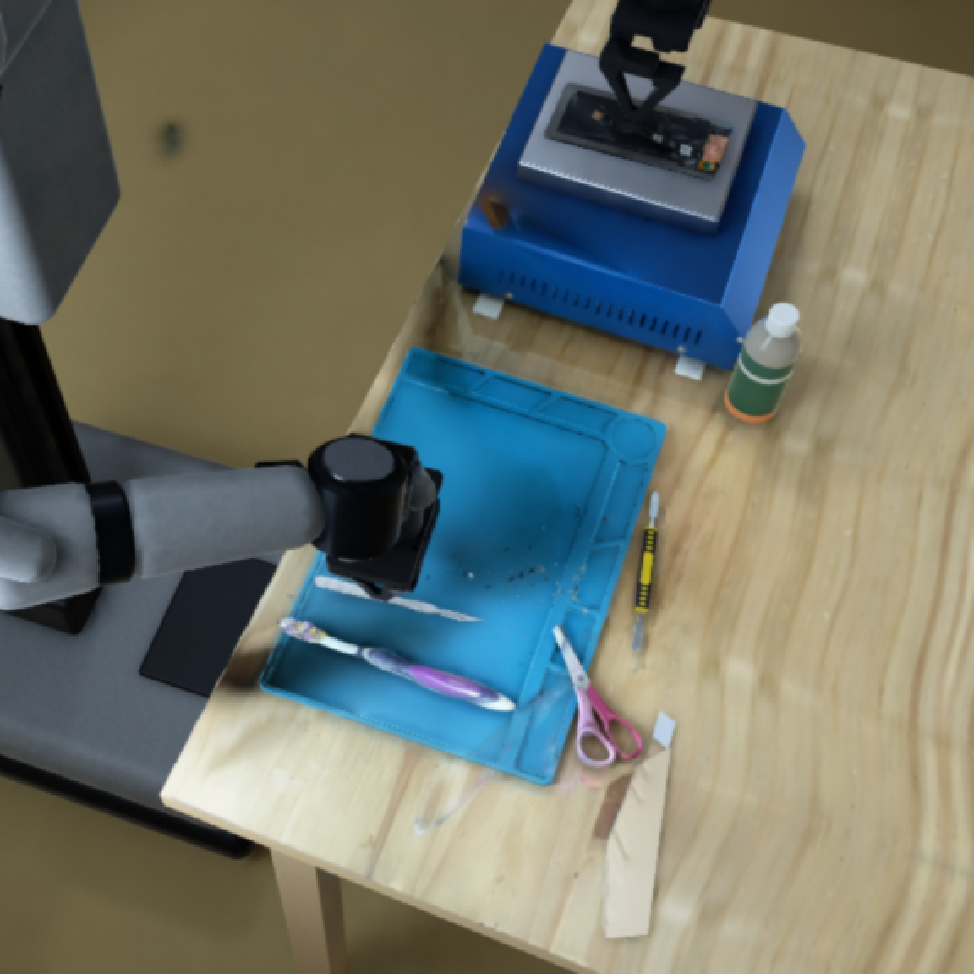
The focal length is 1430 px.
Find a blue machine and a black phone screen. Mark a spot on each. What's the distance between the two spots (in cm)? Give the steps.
Blue machine: pixel (702, 303), depth ≈ 123.0 cm
Black phone screen: pixel (594, 120), depth ≈ 130.4 cm
Offset across the image ≈ 19.3 cm
Depth offset = 130.4 - 123.0 = 7.4 cm
Straight-line distance = sqrt(offset across the image^2 + depth offset^2) = sqrt(19.3^2 + 7.4^2) = 20.7 cm
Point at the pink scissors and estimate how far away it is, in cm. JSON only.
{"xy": [585, 690], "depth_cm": 113.8}
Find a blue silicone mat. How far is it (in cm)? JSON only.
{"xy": [552, 504], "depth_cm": 123.1}
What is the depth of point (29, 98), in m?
1.049
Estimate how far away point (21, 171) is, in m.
1.069
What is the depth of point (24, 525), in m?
0.826
